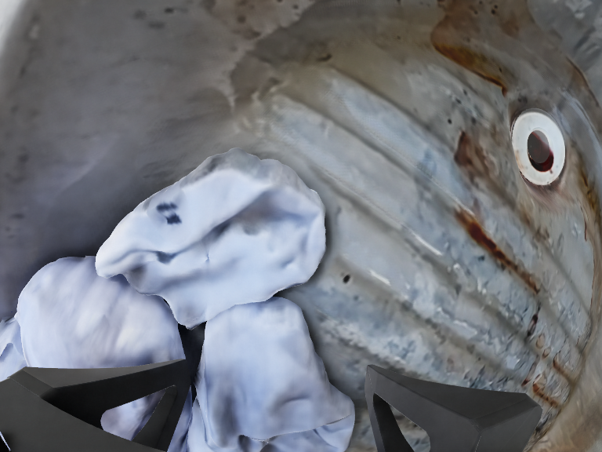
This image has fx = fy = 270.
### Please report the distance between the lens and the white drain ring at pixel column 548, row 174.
15.0 centimeters

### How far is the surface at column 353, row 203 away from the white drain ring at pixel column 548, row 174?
18.0 centimeters

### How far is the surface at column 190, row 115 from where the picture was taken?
12.2 centimeters

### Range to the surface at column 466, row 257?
13.0 centimeters

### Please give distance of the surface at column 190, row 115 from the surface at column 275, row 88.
4.8 centimeters

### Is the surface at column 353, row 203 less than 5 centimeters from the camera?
No

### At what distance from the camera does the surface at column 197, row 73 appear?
11.0 centimeters

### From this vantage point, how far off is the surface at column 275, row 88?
13.4 centimeters

